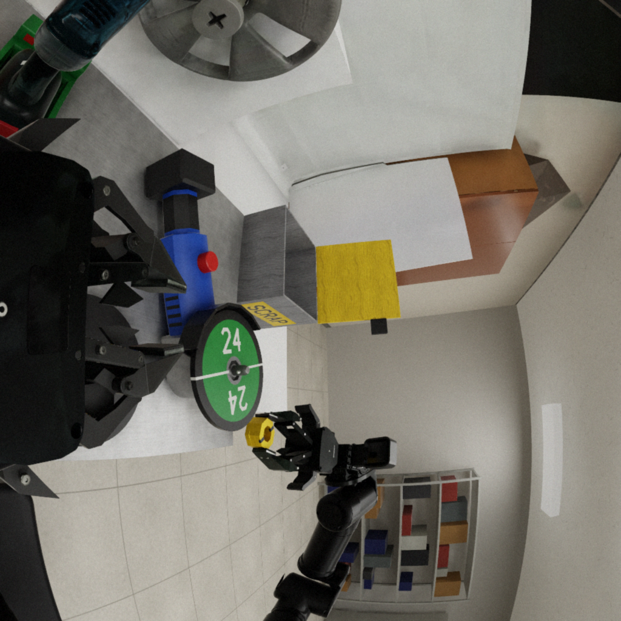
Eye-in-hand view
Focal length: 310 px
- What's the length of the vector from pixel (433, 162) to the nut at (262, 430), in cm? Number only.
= 114.1
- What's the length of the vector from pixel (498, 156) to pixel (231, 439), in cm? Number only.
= 153.0
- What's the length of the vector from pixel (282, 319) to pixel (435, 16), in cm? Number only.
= 94.0
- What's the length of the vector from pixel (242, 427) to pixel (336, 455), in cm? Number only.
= 20.6
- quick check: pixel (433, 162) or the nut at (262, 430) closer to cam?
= nut at (262, 430)
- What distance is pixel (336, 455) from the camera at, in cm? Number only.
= 46.7
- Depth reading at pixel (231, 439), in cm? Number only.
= 44.5
